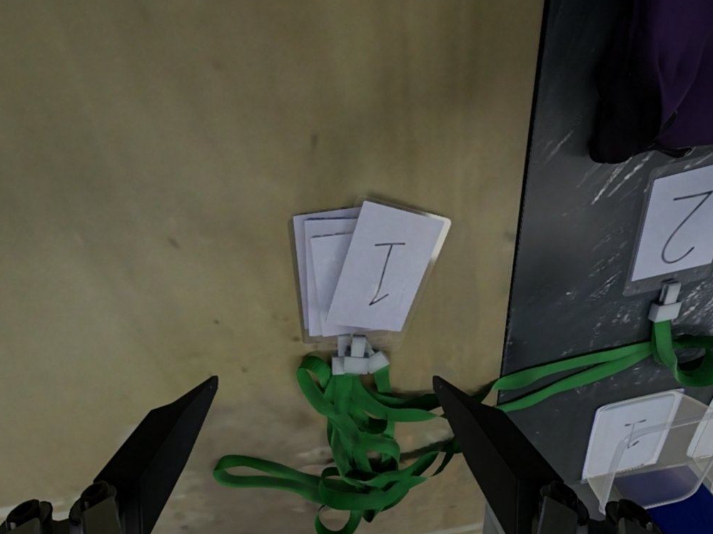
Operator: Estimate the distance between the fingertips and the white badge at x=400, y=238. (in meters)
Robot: 0.105 m
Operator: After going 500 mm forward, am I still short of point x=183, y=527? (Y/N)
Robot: N
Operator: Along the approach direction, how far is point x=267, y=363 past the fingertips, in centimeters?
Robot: 10.8 cm
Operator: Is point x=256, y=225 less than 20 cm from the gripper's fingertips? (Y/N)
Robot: Y
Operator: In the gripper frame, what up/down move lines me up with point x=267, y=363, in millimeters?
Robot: Down by 56 mm
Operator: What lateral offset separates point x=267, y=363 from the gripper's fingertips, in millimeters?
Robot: Left by 53 mm
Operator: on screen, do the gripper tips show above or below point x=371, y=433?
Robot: Above
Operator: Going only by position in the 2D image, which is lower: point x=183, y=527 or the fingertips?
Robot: Point x=183, y=527
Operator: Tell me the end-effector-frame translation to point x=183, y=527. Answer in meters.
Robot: Left by 0.180 m, then down by 0.315 m, then forward by 0.191 m
